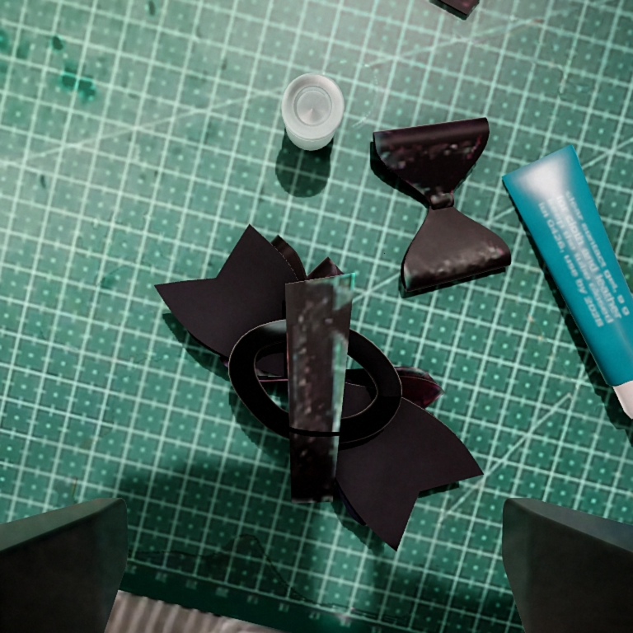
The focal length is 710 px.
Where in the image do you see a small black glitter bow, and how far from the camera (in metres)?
[448, 260], 0.211 metres

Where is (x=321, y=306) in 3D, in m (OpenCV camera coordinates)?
(0.001, -0.003, 0.185)

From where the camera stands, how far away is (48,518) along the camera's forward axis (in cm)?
9.2

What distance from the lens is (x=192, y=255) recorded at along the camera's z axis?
0.218 meters

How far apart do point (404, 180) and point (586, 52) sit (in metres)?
0.068

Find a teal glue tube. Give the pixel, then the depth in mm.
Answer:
[593, 278], 210 mm

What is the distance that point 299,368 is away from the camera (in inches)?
7.38

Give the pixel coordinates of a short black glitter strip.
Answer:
(315, 379)

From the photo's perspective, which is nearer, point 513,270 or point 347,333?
point 347,333

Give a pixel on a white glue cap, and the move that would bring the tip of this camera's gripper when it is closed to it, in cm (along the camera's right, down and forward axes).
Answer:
[321, 110], offset (0.2, -8.9, 7.6)

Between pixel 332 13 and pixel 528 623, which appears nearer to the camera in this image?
pixel 528 623

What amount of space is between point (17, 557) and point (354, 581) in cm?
16.8

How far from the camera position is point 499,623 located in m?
0.228

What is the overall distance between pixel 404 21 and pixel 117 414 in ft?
0.487

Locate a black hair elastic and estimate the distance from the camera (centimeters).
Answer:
(250,386), 18.9 centimeters

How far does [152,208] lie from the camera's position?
0.711 feet

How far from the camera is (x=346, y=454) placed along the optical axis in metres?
0.201

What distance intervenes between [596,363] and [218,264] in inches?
4.67

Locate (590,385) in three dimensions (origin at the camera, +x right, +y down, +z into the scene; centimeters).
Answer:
(8.6, 2.2, 22.2)

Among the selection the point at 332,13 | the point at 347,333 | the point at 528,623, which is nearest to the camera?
the point at 528,623

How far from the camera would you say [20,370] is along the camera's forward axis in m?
0.221

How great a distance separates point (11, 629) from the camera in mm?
75
